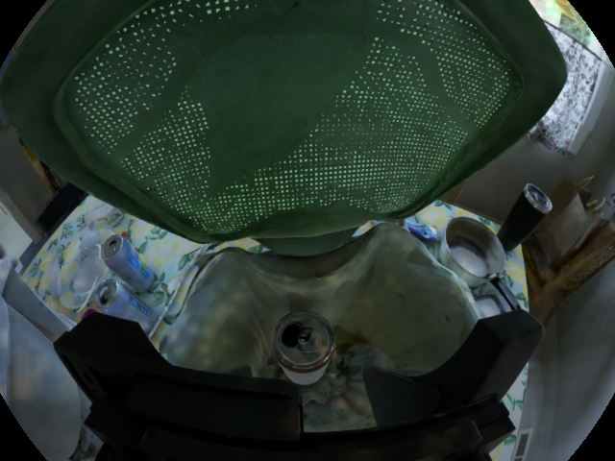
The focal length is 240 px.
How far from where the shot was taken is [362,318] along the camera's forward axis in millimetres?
315

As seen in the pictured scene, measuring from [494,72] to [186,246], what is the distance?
1.821 feet

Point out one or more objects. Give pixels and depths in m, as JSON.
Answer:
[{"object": "saucepan", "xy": [462, 242], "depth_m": 0.489}, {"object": "black tumbler", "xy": [530, 215], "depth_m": 0.369}]

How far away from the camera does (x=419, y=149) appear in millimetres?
152

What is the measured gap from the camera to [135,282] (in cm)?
37.2

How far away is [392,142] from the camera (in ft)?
0.48

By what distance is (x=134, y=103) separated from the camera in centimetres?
8.2

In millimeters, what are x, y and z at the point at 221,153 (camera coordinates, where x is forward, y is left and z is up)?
(132, 51, 46)

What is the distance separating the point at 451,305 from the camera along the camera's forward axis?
18.5cm

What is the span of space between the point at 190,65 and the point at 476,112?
16.6 centimetres

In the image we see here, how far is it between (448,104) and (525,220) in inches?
19.35

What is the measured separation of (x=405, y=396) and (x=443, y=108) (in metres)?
0.16

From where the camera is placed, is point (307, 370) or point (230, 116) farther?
point (307, 370)

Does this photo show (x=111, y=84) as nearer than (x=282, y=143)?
Yes

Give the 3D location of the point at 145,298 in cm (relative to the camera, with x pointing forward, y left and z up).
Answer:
(39.4, 32.7, -13.7)

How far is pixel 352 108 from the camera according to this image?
121 millimetres

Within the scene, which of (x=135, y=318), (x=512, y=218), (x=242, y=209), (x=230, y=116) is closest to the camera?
(x=230, y=116)

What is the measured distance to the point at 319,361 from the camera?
177 mm
